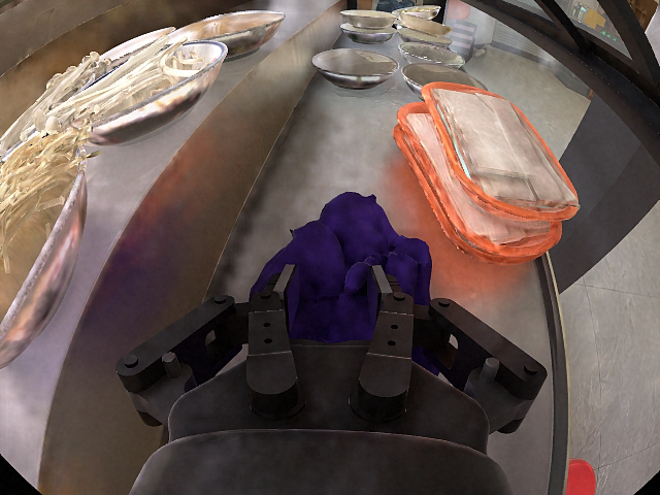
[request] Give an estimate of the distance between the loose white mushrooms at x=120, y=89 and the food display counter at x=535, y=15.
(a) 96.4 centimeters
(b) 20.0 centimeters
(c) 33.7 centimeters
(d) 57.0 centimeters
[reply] c
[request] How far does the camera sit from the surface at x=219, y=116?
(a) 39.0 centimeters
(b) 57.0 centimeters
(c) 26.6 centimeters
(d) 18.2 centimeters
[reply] d
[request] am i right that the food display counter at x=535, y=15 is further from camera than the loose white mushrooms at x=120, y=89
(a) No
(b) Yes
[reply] b
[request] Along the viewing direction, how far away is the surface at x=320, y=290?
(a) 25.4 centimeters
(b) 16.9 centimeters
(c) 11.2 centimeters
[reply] b
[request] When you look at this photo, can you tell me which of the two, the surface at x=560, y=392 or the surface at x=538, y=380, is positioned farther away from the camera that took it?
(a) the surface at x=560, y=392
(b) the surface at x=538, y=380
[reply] a
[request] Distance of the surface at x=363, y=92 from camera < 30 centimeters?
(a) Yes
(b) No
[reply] b
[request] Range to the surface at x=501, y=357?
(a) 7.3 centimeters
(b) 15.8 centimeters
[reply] a
